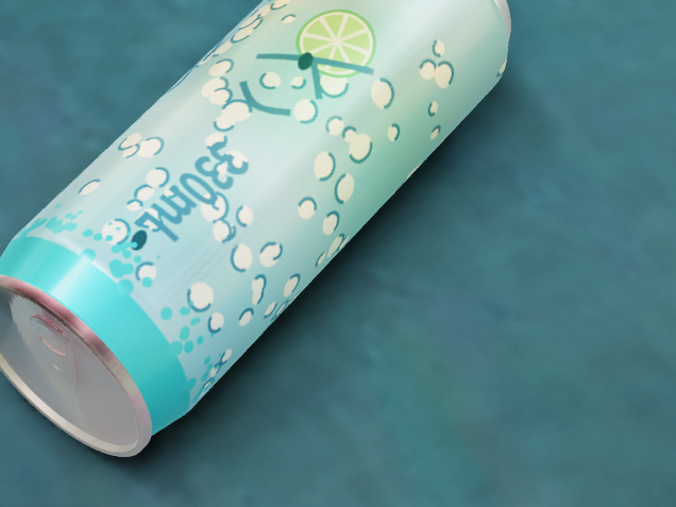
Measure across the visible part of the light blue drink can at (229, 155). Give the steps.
Real size ≈ 5.6 cm
Opposite edges: (166, 92), (333, 258)
Size in the image = √((333 - 166)² + (258 - 92)²) = 235 px
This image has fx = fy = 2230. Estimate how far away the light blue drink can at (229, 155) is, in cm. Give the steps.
Distance from the camera = focal length × real size / size in the image = 2230 × 5.6 / 235 = 53.1 cm
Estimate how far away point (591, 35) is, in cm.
60.5
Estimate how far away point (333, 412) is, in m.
0.533
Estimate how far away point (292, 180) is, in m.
0.513
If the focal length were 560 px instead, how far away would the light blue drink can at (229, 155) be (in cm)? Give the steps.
Distance from the camera = focal length × real size / size in the image = 560 × 5.6 / 235 = 13.3 cm
